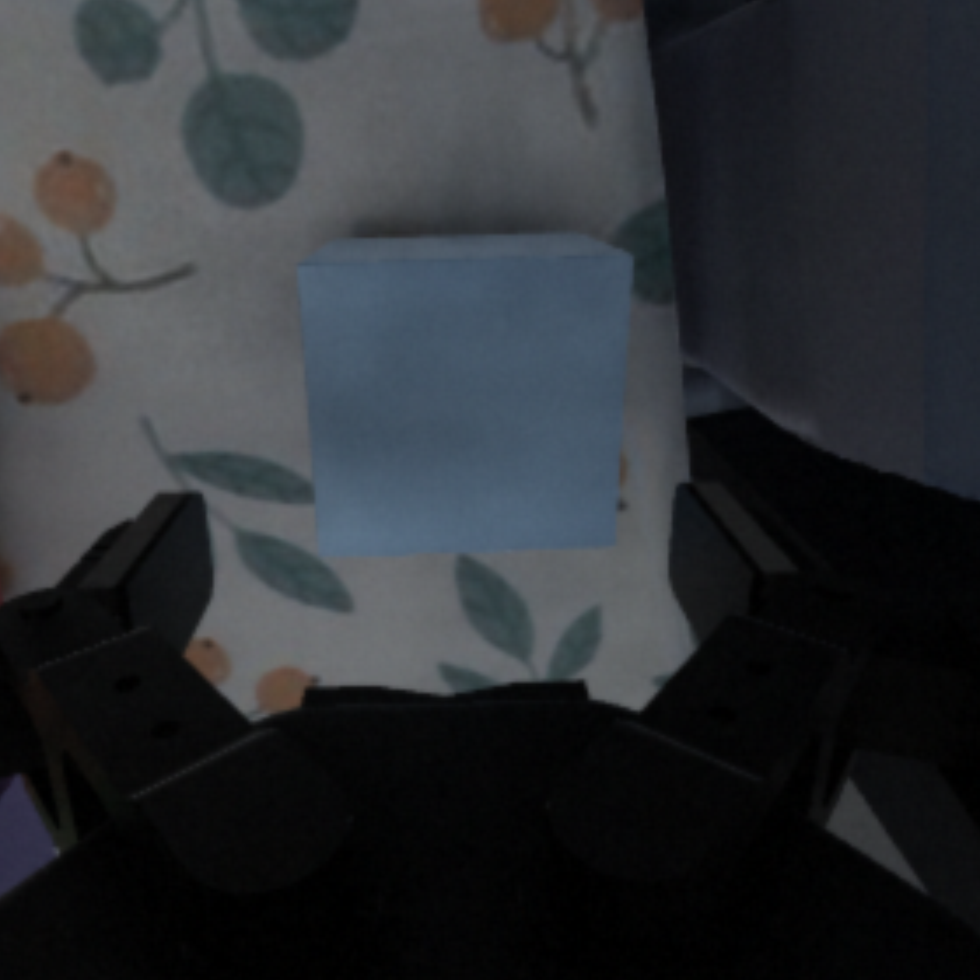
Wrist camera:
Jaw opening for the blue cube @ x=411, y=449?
7.0 cm
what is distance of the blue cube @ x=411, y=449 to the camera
18.1 cm
